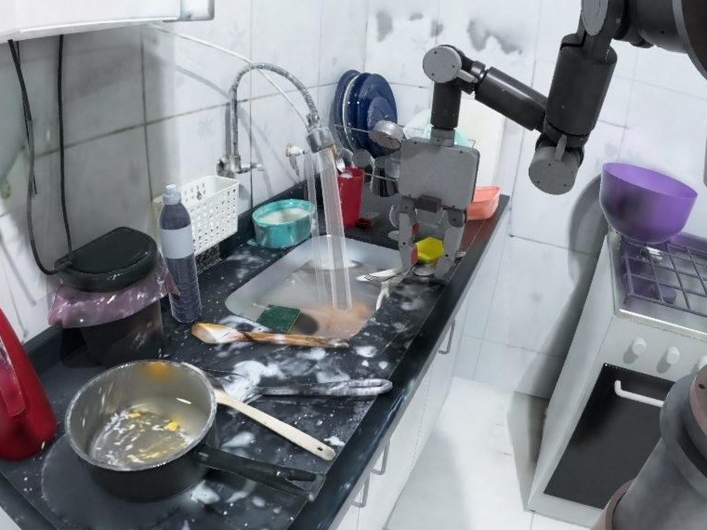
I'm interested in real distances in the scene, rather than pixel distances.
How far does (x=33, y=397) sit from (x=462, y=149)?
782mm

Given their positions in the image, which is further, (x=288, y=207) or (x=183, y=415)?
(x=288, y=207)

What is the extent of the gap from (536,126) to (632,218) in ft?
1.859

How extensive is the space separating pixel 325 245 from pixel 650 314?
0.776 meters

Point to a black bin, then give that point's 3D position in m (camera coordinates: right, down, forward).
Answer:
(127, 309), at (-0.299, 0.058, 0.589)

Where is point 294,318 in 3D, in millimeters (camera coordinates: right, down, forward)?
(-115, 103, 923)

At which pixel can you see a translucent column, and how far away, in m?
(317, 142), 0.845 m

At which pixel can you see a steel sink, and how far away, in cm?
[280,271], 105.3 cm

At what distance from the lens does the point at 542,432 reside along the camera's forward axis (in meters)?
1.574

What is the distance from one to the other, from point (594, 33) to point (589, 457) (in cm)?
101.8

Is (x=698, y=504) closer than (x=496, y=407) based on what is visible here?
Yes

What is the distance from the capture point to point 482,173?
1429mm

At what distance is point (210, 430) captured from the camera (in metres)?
0.507

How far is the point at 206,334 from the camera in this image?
2.494 feet

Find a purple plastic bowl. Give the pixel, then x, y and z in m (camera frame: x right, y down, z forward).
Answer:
(634, 197), at (0.721, -0.176, 1.090)

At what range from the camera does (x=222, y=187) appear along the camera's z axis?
0.940 metres

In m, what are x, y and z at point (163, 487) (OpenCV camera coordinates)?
(-0.207, 0.242, 0.460)

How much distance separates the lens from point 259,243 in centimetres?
107.1

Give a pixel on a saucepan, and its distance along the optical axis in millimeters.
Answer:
(154, 441), 551 millimeters

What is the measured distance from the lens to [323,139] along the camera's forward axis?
84.4cm

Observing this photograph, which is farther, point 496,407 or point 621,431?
point 496,407

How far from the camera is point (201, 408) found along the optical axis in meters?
0.597
